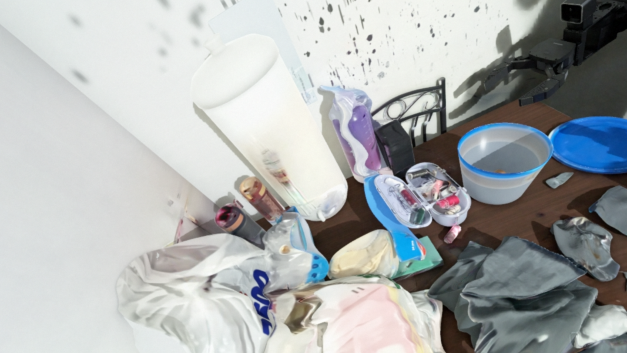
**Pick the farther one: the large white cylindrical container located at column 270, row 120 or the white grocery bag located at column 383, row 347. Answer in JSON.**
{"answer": "large white cylindrical container"}

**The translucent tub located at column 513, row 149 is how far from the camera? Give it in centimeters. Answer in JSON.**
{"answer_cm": 66.1}

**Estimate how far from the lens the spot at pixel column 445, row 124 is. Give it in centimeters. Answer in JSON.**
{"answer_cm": 89.6}

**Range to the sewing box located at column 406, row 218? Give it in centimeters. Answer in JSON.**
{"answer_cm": 63.4}

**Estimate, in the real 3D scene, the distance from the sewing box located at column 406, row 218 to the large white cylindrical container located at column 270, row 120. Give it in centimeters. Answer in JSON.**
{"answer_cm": 41.5}

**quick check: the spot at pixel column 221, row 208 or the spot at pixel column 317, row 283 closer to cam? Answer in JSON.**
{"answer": "spot at pixel column 317, row 283"}

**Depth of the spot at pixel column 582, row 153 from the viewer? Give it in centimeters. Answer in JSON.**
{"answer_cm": 65.3}

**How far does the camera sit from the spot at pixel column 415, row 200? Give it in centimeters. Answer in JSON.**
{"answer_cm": 67.4}

